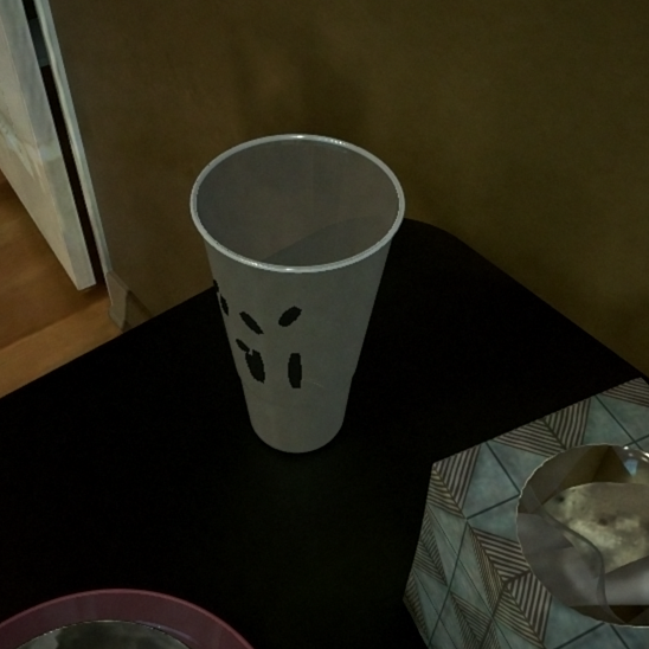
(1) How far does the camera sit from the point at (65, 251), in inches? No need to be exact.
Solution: 57 inches
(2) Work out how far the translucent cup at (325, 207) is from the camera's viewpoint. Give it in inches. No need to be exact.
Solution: 17 inches
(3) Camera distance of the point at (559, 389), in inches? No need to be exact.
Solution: 20 inches
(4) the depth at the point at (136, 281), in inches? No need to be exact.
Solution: 53 inches
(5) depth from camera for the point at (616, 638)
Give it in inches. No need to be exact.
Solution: 11 inches
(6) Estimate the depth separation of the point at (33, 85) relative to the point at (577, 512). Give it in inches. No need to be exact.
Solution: 34 inches
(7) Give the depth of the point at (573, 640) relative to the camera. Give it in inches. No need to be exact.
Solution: 11 inches
